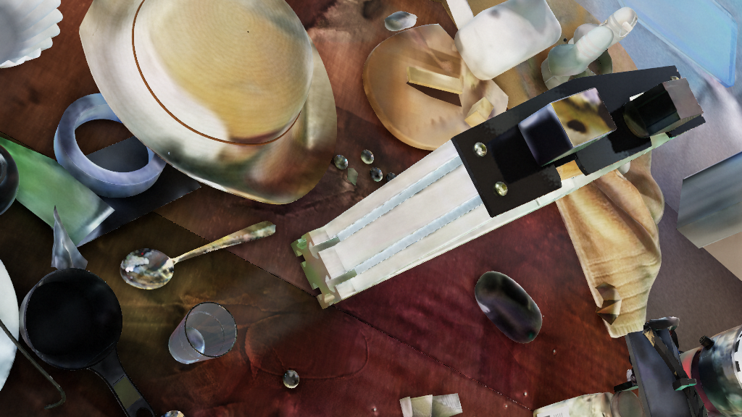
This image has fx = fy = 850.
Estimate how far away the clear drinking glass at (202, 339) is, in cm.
82.5
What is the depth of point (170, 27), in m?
0.815
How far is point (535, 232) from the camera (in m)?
1.186
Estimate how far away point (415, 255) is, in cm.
83.3
